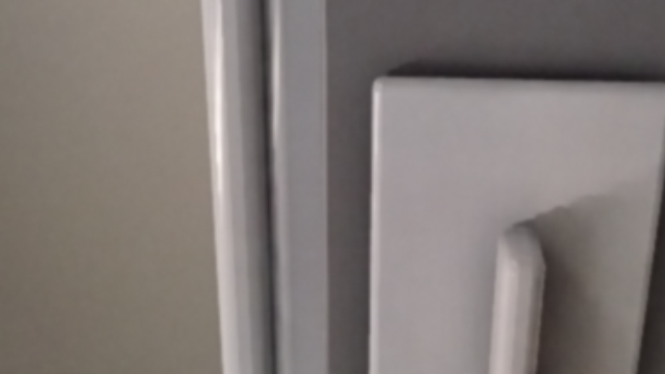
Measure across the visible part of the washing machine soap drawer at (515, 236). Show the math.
Actual size ≈ 4.9 cm
Opposite edges: (371, 235), (656, 238)
Apparent size = sqrt((656 - 371)^2 + (238 - 235)^2) = 285 px
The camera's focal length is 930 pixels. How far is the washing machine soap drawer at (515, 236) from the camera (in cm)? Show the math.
Depth = focal length * actual size / apparent size = 930 * 4.9 / 285 = 16.0 cm
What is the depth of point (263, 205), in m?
0.164
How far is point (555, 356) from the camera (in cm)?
16.7
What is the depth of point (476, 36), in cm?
15.0
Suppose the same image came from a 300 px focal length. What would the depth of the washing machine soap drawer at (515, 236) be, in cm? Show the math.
Depth = focal length * actual size / apparent size = 300 * 4.9 / 285 = 5.2 cm
